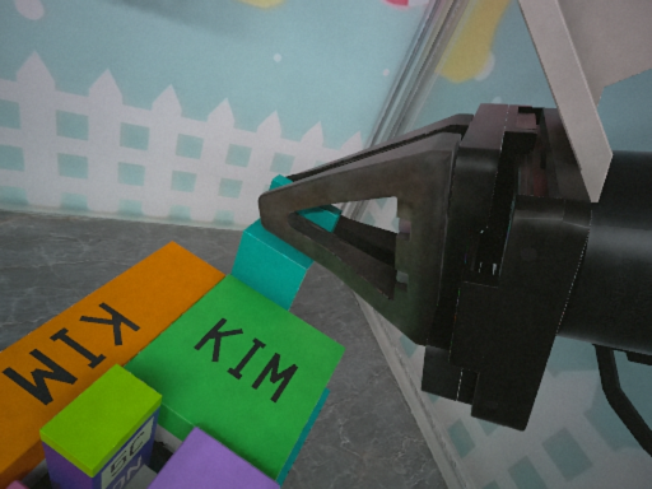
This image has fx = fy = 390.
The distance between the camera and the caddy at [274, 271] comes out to 160 mm.
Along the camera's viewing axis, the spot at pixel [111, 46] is 387 mm out.
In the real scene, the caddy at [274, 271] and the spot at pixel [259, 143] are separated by 375 mm, point to point.
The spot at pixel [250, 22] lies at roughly 410 mm from the camera.
